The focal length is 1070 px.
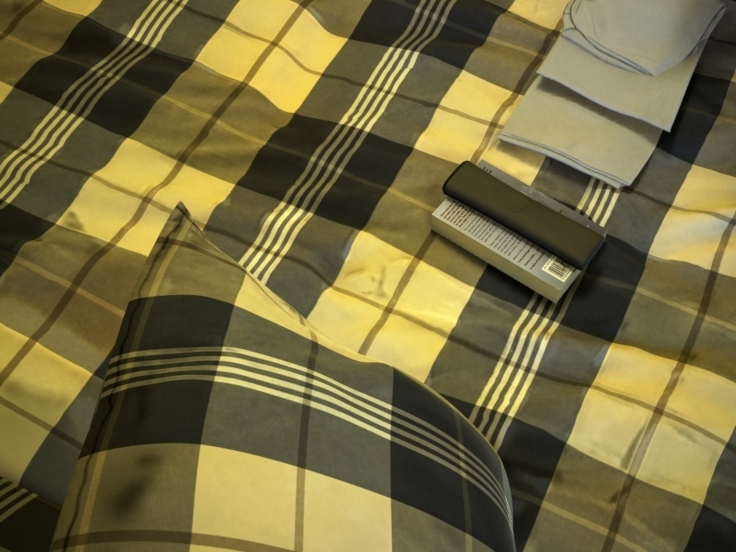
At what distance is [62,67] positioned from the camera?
1.324 metres

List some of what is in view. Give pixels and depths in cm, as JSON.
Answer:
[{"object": "dark elongated box", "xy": [571, 238], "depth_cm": 118.2}, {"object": "folded cloth", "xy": [654, 99], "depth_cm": 132.0}]

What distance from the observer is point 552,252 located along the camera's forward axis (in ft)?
3.889

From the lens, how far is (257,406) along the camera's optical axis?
824 millimetres

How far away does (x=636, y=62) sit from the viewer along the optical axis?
4.441ft

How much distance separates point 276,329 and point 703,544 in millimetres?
483

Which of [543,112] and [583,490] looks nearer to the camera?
[583,490]

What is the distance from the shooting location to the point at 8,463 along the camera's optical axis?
1035 mm

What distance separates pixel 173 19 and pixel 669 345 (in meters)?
0.744

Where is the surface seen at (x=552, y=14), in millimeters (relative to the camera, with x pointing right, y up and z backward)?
(252, 356, -1458)

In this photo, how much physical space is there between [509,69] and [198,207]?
44.9 cm

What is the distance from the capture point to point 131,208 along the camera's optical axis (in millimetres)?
1214

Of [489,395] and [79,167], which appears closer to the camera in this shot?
[489,395]

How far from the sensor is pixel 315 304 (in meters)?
1.162

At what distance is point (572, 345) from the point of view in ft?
3.780

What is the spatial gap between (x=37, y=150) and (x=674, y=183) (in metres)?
0.758

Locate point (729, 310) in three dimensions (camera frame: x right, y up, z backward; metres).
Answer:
(0.400, -0.038, -1.186)

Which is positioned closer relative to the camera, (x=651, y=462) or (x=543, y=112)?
(x=651, y=462)
